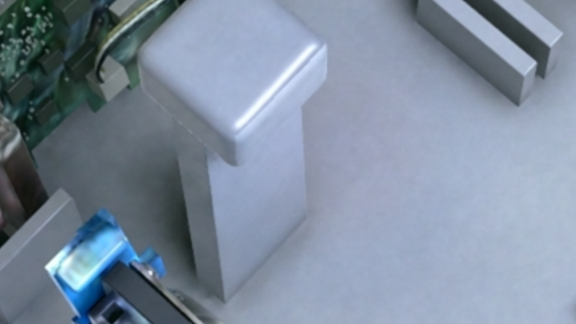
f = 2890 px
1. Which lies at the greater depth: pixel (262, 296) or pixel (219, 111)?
Probably pixel (262, 296).
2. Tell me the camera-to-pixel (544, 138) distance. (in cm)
Roughly 72.7 centimetres from the viewpoint.
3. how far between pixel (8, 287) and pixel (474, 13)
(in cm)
13.3 centimetres or so.
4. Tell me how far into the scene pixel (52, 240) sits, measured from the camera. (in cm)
Approximately 69.3 centimetres.
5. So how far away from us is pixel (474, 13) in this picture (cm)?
It's 71.3 centimetres away.
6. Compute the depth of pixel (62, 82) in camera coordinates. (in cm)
Roughly 69.6 centimetres from the viewpoint.
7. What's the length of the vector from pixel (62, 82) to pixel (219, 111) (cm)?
Around 11.9 centimetres.
